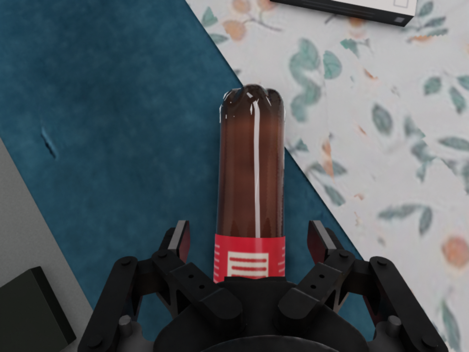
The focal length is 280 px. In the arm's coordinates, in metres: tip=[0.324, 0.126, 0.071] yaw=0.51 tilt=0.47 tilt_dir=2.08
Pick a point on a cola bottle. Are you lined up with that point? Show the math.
Cola bottle: at (249, 133)
Spot straight below the gripper: (248, 227)
Gap right in the image: about 0.002 m
Gap up in the image: about 0.072 m
Image right, in the arm's axes = (cos(yaw), sin(yaw)) = (cos(0.51), sin(0.51)) = (0.873, 0.488)
Image up, in the arm's axes = (-sin(yaw), cos(yaw)) = (-0.488, 0.873)
Move = gap right * image right + gap up * image up = 0.002 * (0.873, 0.488) + 0.072 * (-0.488, 0.873) = (-0.033, 0.064) m
Target = tip + move = (0.324, 0.126) + (-0.033, 0.064) = (0.291, 0.190) m
Length of the move = sqrt((-0.033)^2 + 0.064^2) = 0.072 m
Lined up (within 0.02 m)? 0.072 >= 0.02, so no
